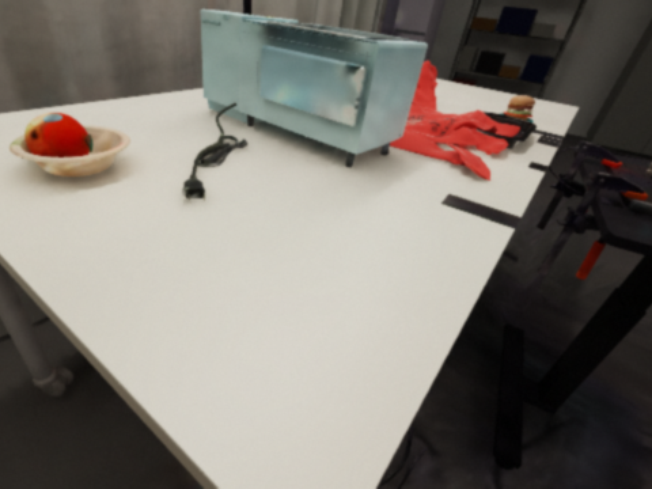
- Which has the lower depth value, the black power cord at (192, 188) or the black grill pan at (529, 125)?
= black power cord
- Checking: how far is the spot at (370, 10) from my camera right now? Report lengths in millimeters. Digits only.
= 1816
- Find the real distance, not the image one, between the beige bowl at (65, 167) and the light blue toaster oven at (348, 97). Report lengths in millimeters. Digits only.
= 442
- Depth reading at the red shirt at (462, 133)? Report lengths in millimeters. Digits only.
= 854
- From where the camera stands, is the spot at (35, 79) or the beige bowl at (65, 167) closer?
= beige bowl at (65, 167)
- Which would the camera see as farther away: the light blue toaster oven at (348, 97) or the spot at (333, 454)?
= light blue toaster oven at (348, 97)
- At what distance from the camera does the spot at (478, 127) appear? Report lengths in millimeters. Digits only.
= 889
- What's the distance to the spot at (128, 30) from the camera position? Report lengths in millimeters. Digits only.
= 972
